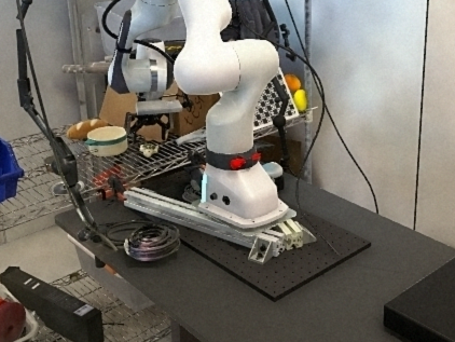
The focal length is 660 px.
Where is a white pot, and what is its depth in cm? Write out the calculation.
Location: (109, 142)
Endpoints: (85, 141), (127, 141)
Span in the image = 127 - 85 = 42 px
Physical span ~ 12.9 cm
Depth = focal length * physical span / span in the image = 660 * 12.9 / 42 = 202.7 cm
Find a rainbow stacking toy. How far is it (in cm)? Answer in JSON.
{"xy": [12, 324], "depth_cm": 193.8}
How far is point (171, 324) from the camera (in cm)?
191.2
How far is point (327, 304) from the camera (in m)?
1.32
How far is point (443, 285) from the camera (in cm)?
128.9
